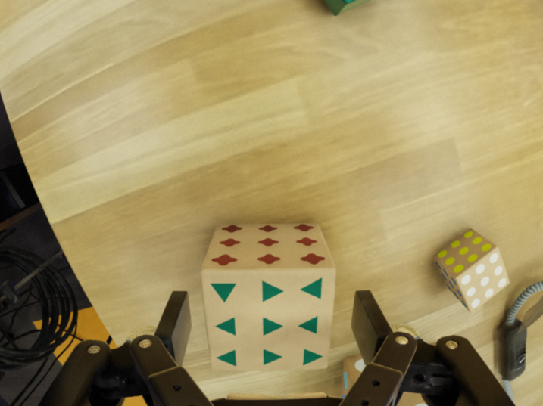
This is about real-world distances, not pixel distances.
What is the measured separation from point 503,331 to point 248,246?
0.645 ft

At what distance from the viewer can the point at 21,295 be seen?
76.8 centimetres

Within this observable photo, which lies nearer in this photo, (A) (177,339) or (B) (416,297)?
(A) (177,339)

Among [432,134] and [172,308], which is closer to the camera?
[172,308]

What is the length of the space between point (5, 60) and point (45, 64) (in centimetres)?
3.1

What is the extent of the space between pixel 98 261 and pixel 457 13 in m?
0.247

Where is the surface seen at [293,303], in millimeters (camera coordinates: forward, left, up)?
(138, -9, -40)

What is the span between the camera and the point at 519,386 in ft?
0.776

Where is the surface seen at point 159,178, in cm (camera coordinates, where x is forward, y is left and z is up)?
(17.6, 5.8, 1.3)

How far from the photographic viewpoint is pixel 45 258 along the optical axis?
0.964m

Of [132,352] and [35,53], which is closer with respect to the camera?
[132,352]

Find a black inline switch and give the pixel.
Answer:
(516, 335)

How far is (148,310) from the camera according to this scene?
198 millimetres

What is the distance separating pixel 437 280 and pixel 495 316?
68 millimetres

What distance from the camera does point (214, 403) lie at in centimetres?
8.9

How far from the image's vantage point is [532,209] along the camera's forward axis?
0.187 m

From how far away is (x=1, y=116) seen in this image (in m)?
0.831

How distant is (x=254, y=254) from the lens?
0.481 ft
